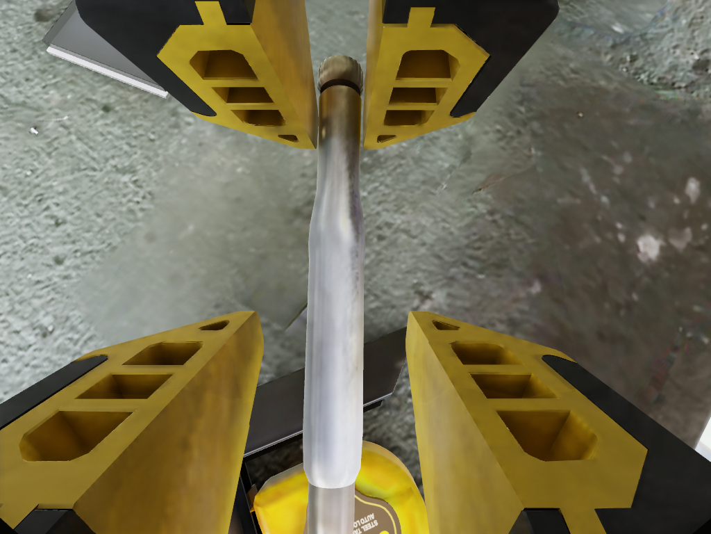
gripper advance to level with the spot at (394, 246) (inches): 4.3
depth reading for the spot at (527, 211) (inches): 8.6
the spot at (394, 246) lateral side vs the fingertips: right
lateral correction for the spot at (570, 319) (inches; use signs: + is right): +5.0
